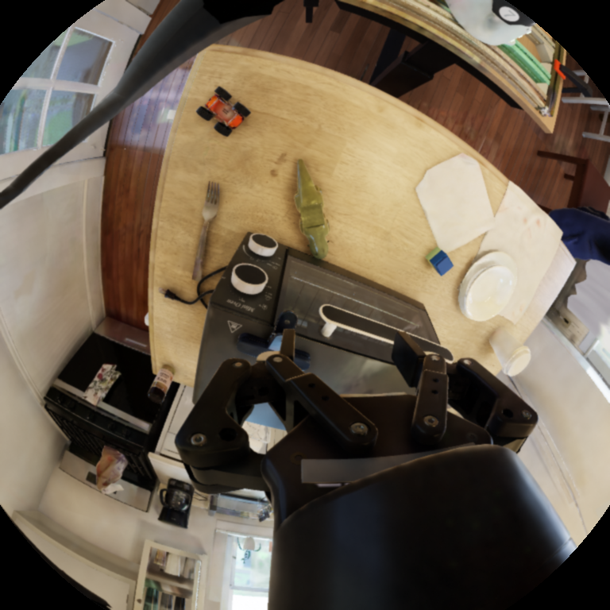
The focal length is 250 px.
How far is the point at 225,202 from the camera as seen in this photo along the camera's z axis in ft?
1.257

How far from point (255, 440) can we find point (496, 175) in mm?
744

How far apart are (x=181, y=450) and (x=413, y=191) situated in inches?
17.65

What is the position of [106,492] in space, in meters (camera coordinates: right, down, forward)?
(-1.077, 1.017, 0.776)

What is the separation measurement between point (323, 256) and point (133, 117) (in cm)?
148.5

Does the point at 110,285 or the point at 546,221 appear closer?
the point at 546,221

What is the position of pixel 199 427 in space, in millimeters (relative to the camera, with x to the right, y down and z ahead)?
(-34, 40, 70)

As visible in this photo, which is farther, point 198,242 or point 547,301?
point 547,301

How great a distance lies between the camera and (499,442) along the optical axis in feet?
0.224

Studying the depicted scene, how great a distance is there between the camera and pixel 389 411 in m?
0.086

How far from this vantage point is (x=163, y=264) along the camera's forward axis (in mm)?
441

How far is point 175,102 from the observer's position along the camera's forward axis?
2.933 ft

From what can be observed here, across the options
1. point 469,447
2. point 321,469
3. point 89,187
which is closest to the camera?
point 469,447

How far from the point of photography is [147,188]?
1.142 metres

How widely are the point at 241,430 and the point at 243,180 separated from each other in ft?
1.271

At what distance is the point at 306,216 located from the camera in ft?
1.151

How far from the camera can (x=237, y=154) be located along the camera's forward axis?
1.117ft
